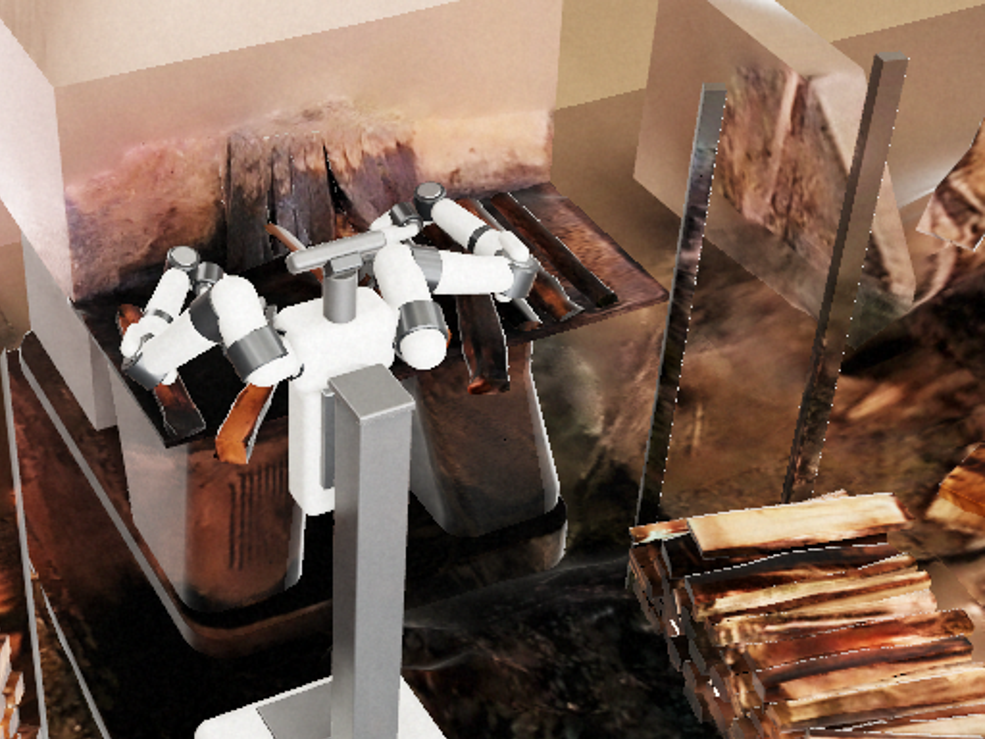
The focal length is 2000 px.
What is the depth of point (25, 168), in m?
4.369
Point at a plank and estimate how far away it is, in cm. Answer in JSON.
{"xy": [916, 599], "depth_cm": 426.2}
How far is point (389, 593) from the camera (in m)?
3.665
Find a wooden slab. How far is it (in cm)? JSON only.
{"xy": [476, 337], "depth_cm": 412.5}
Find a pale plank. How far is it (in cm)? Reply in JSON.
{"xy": [807, 524], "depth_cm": 442.4}
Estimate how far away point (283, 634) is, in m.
4.548
